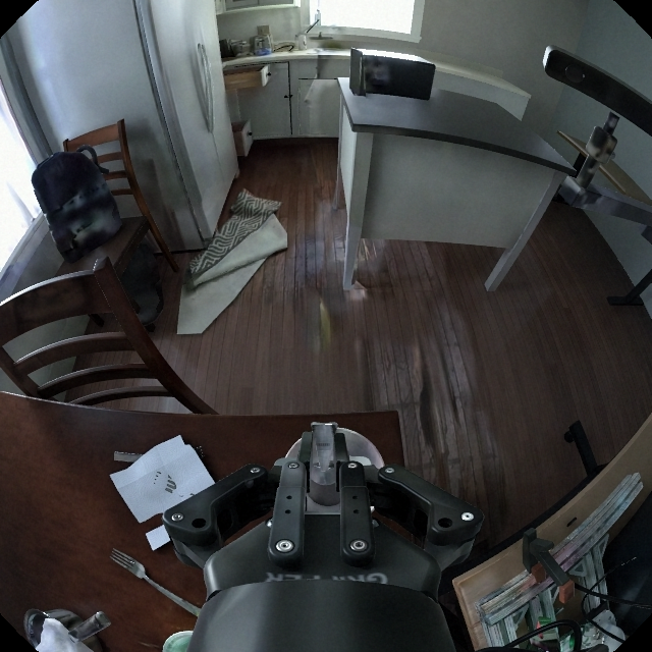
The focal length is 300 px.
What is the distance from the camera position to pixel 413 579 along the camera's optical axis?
0.070m

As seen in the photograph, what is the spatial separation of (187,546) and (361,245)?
5.748 ft

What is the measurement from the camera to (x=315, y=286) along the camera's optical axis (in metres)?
1.549

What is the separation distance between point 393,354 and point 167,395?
1.007m

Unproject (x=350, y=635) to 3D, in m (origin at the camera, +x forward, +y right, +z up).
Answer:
(0.036, 0.005, -0.060)

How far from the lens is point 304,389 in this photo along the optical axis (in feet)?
4.129

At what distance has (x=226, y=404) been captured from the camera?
1210 millimetres

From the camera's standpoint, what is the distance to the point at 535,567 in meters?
0.260

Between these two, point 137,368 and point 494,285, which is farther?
point 494,285

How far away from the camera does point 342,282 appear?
1567 mm

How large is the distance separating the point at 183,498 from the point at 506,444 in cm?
130.9

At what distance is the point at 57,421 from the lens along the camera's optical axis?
1.347 feet

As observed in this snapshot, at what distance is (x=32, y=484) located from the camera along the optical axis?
0.331 metres

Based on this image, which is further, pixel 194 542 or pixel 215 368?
pixel 215 368

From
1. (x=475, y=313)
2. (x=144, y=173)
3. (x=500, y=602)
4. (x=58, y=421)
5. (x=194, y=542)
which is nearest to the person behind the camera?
(x=194, y=542)

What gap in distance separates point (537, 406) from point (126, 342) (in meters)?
1.645

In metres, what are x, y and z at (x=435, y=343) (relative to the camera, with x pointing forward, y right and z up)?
(1.386, 0.531, -0.086)
